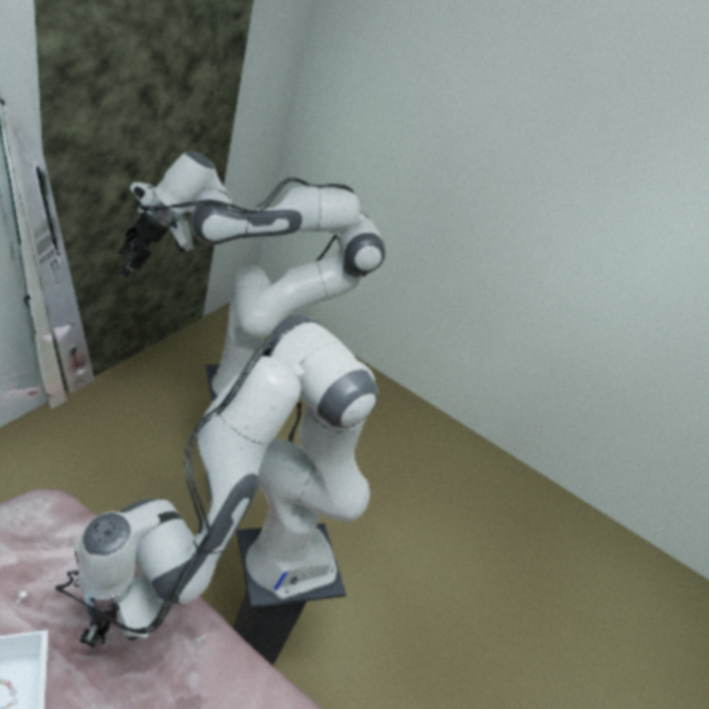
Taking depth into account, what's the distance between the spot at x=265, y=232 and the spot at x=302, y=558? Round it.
0.8 m
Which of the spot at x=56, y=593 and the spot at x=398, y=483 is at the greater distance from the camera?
The spot at x=398, y=483
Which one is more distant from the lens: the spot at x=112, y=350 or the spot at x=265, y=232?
The spot at x=112, y=350
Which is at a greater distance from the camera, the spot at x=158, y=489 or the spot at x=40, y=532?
The spot at x=158, y=489
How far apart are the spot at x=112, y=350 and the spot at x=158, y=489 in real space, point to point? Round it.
0.7 m
